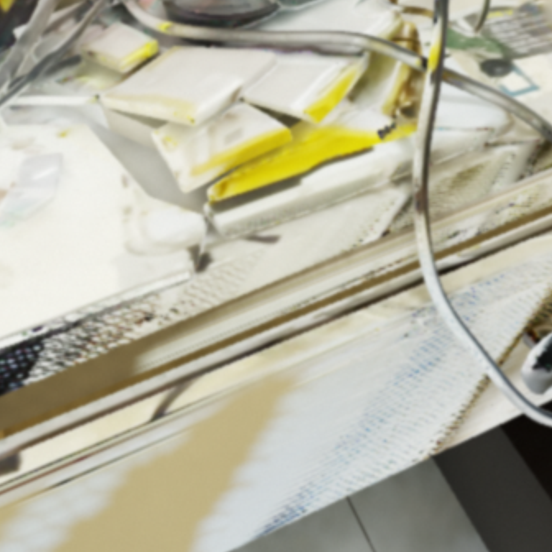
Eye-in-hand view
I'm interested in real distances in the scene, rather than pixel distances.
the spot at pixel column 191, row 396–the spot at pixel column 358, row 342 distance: 70 mm
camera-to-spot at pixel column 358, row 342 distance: 349 mm
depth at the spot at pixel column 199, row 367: 357 mm
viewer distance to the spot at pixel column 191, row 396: 338 mm
